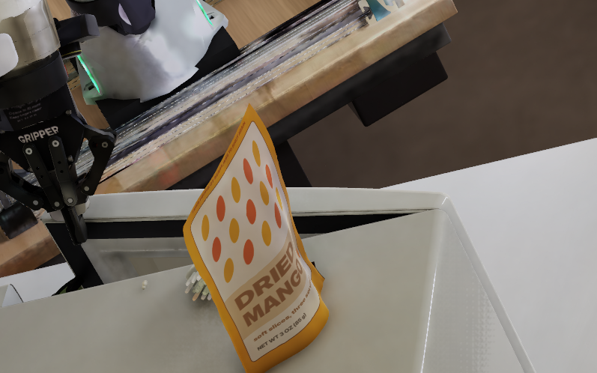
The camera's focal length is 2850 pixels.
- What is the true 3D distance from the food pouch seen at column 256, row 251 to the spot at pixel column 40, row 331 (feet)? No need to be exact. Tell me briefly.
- 1 foot
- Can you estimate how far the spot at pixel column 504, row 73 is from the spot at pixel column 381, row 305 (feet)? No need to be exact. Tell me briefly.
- 7 feet
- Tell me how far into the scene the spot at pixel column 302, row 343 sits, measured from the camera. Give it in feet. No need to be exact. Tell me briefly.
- Roughly 8 feet.
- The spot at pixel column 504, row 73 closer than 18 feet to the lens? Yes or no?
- Yes.
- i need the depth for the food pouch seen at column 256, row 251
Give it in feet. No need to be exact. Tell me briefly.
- Looks like 8 feet.
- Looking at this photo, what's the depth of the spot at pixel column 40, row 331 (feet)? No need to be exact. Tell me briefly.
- The depth is 8 feet.
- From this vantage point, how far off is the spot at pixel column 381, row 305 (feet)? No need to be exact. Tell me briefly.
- The camera is 8 feet from the spot at pixel column 381, row 305.
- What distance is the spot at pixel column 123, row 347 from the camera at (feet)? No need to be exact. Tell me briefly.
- I'd say 8 feet.
